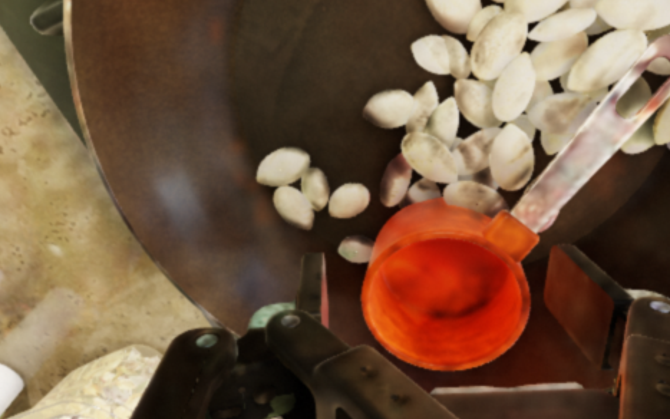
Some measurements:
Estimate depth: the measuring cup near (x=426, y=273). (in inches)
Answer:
7.3
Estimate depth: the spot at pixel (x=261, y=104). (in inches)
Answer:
6.7
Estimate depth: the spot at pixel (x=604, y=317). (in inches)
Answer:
4.9
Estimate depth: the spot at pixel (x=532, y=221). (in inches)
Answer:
5.7
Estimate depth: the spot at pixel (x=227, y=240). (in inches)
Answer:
7.2
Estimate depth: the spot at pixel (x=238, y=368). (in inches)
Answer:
4.2
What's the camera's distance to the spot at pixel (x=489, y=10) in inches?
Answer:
5.4
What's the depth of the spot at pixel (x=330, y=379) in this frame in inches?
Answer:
3.5
